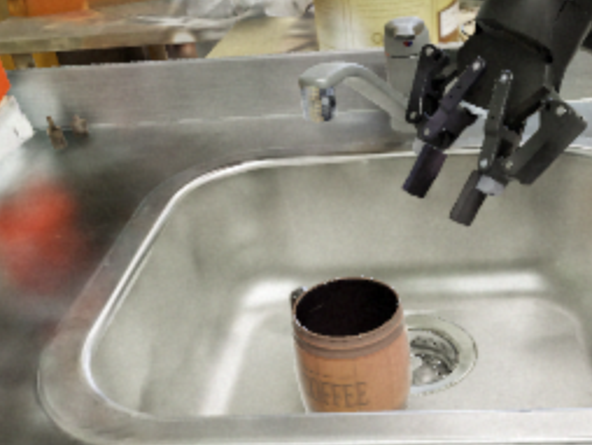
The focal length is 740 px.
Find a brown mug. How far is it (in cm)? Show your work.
Pixel: (350, 357)
Edge pixels: (293, 348), (410, 342)
Apparent size = √((410 - 293)² + (348 - 342)²) = 117 px
Real size ≈ 9.0 cm
Distance = focal length · real size / apparent size = 740 · 9.0 / 117 = 56.9 cm
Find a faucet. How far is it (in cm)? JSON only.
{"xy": [320, 87], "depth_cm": 47.4}
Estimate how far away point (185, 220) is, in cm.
67.1
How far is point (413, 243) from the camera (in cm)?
74.9
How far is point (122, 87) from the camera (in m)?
0.793
